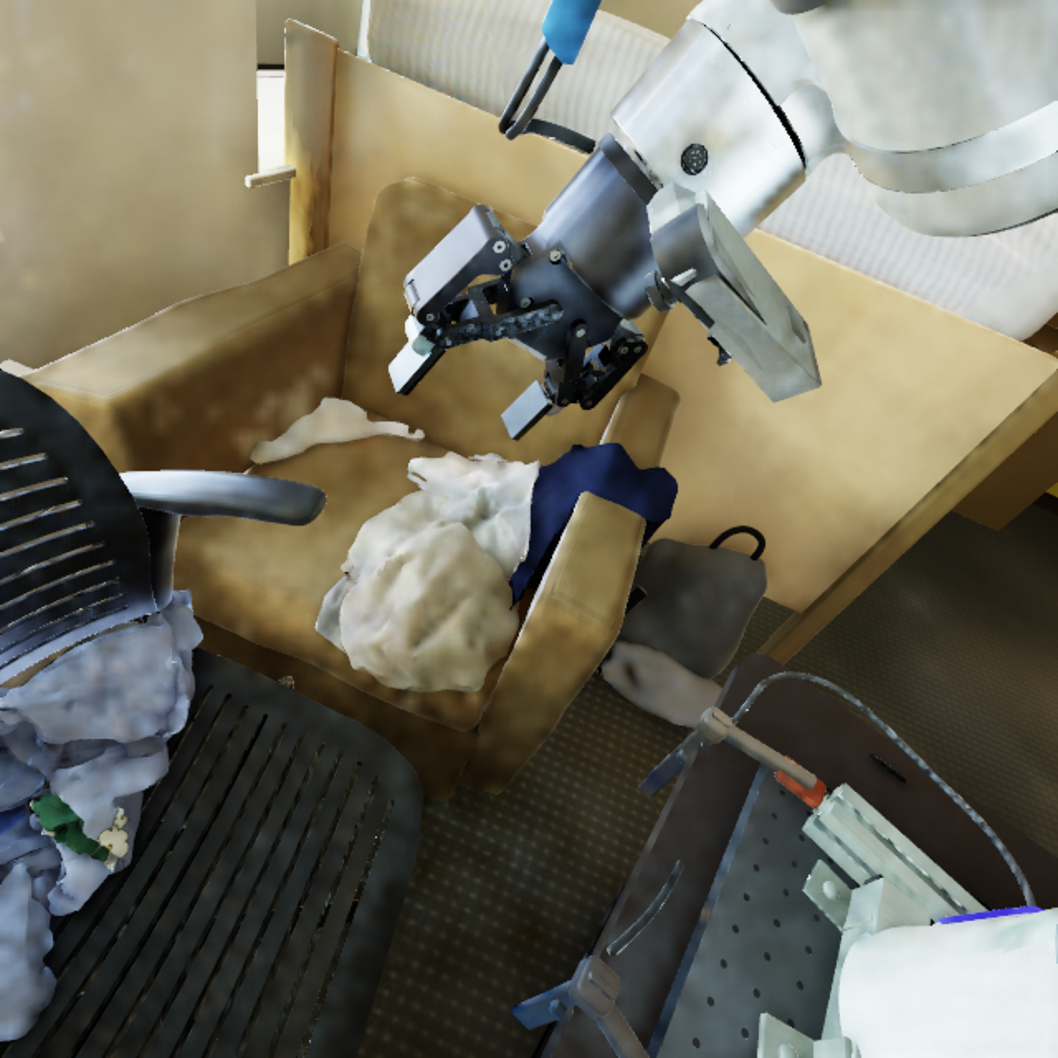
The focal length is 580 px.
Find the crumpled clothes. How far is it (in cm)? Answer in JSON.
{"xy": [455, 620], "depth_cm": 79.7}
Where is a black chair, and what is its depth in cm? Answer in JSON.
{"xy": [159, 876], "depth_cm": 59.9}
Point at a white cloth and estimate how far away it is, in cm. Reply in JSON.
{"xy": [346, 415], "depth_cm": 115.4}
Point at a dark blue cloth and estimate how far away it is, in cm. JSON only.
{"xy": [587, 465], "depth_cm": 93.9}
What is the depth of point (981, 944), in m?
0.324
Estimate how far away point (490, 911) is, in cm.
105.7
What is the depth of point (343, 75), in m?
1.111
